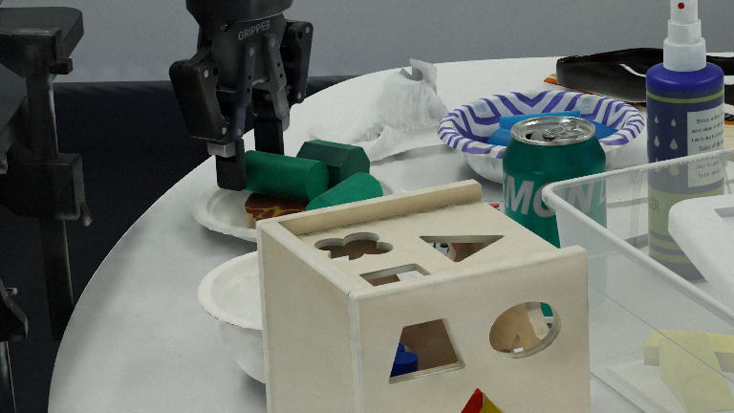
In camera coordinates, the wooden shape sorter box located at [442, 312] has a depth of 1.56 meters.
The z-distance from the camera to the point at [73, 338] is 1.88 meters.
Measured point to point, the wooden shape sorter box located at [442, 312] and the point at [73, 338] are 0.39 meters apart.
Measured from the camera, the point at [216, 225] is 2.01 meters away.
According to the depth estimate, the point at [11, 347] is 3.88 meters from the camera.
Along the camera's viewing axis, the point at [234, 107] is 2.03 meters out.
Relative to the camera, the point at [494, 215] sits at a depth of 1.67 meters.
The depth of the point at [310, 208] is 2.02 meters.
